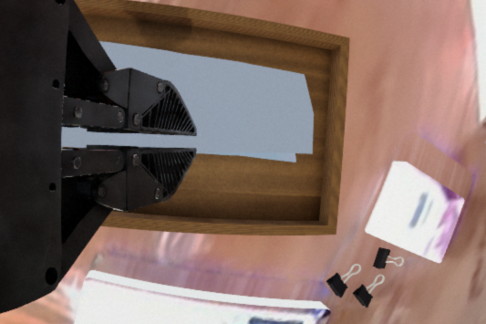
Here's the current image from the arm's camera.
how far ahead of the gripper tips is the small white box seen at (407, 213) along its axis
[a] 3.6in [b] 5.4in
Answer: b
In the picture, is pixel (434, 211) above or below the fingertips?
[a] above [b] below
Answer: b
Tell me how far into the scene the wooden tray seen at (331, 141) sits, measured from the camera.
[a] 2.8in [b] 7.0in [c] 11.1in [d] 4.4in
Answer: c
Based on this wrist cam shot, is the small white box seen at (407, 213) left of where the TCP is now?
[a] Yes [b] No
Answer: b
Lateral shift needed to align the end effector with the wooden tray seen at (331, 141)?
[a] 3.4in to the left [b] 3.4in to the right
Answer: b
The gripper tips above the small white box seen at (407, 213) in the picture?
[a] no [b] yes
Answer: b
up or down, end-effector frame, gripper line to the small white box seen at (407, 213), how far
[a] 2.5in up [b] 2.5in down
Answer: b
